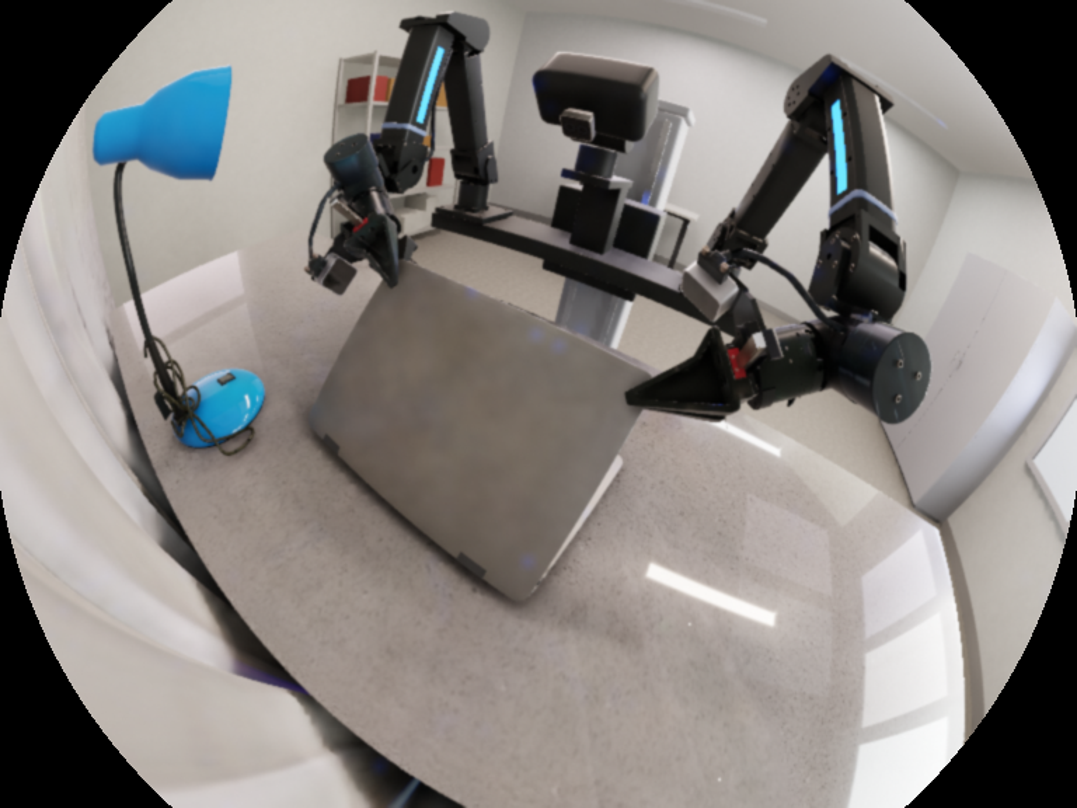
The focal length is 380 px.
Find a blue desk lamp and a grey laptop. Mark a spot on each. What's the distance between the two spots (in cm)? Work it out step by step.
Blue desk lamp: pixel (198, 150), depth ≈ 18.0 cm
Grey laptop: pixel (522, 452), depth ≈ 29.5 cm
Difference across the image ≈ 39.5 cm
Depth difference = 29.5 − 18.0 = 11.5 cm
Total distance = √(difference across the image² + depth difference²) = √(39.5² + 11.5²) = 41.1 cm
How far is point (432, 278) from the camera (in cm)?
35.3
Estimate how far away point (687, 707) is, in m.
0.226
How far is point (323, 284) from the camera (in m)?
0.386
